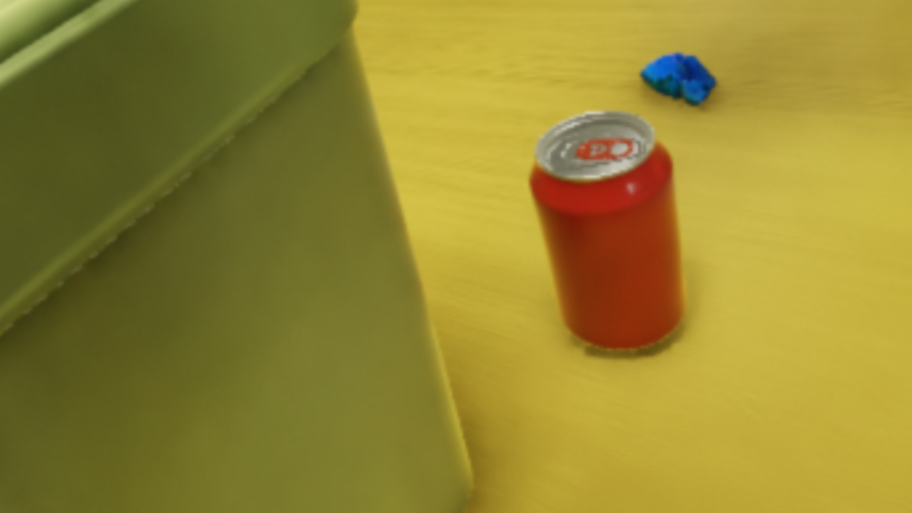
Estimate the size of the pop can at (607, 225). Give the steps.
Physical size ≈ 12.0 cm
Edges: (593, 111), (623, 350)
Apparent size = sqrt((623 - 593)^2 + (350 - 111)^2) = 241 px
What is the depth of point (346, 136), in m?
0.257
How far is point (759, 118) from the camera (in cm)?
54.4
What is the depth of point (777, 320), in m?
0.412
